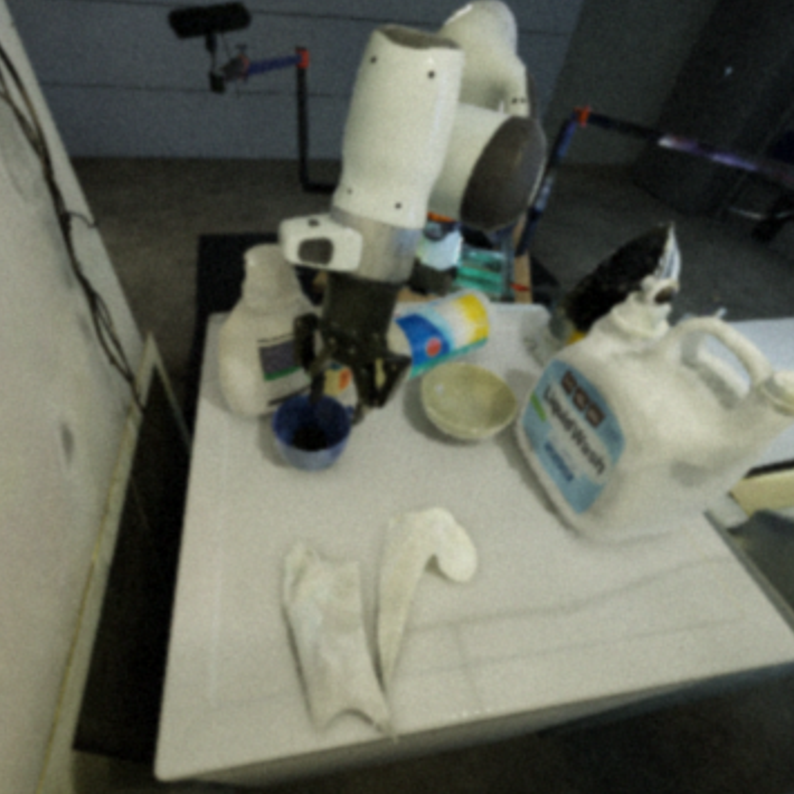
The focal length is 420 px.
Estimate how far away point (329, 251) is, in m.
0.36
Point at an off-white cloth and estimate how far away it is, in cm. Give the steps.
Position in the image: (323, 596)
Edge pixels: (299, 652), (366, 637)
Size in pixels = sqrt((366 - 299)^2 + (652 - 637)^2) = 69 px
Real size: about 6.6 cm
Distance = focal length * real size / size in pixels = 420 * 6.6 / 69 = 40.2 cm
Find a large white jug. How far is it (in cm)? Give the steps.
Position in the image: (638, 461)
Edge pixels: (579, 340), (718, 500)
Size in pixels = sqrt((718 - 579)^2 + (500 - 340)^2) = 212 px
Real size: about 23.6 cm
Distance = focal length * real size / size in pixels = 420 * 23.6 / 212 = 46.8 cm
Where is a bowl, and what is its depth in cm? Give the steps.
Position in the image: (457, 412)
Edge pixels: (422, 400), (516, 400)
Size in pixels = 516 - 422 = 94 px
Real size: about 13.7 cm
Distance = focal length * real size / size in pixels = 420 * 13.7 / 94 = 61.2 cm
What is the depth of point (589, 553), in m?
0.52
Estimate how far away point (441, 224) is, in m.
1.09
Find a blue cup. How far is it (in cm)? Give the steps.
Position in the image: (282, 421)
Edge pixels: (273, 429), (348, 437)
Size in pixels = sqrt((348 - 273)^2 + (437 - 429)^2) = 75 px
Real size: about 10.7 cm
Distance = focal length * real size / size in pixels = 420 * 10.7 / 75 = 59.9 cm
